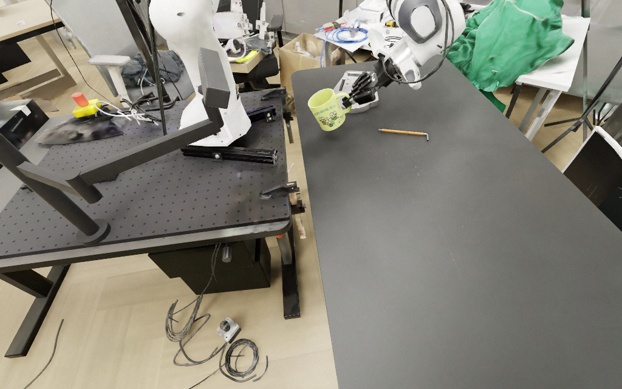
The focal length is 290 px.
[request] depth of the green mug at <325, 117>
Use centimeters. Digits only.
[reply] 86.6
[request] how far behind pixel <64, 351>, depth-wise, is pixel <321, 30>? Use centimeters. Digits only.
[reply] 30.8
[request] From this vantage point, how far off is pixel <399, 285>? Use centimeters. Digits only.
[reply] 61.7
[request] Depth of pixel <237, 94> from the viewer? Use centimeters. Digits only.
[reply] 81.7
